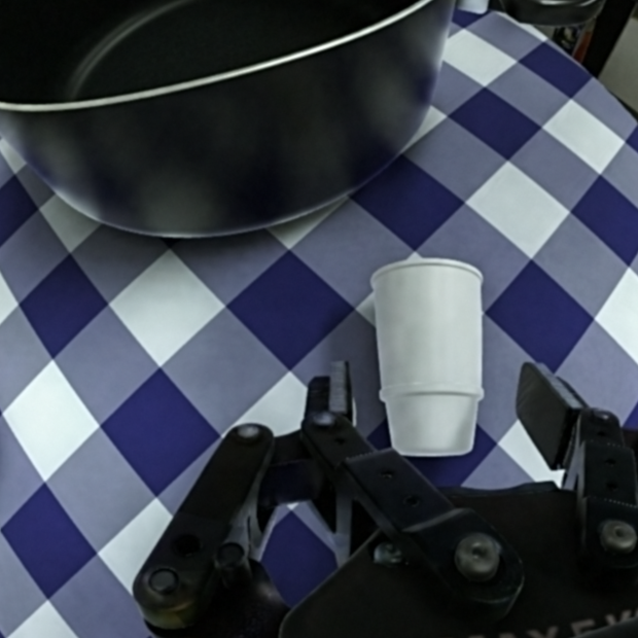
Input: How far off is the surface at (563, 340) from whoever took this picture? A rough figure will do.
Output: 8 inches
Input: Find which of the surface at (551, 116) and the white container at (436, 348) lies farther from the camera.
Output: The surface at (551, 116)
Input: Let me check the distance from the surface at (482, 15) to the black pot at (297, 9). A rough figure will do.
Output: 5 inches
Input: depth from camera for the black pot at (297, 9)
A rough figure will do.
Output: 11 inches
